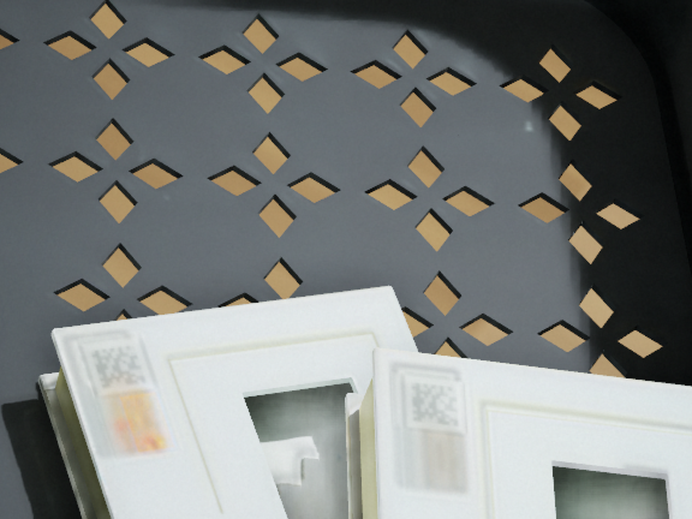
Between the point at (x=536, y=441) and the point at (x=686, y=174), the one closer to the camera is the point at (x=536, y=441).
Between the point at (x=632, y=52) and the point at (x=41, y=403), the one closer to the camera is the point at (x=41, y=403).
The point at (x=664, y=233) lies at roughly 57.2 cm from the camera.
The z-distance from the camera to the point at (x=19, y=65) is 56.2 cm.
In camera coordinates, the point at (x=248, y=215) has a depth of 55.2 cm.
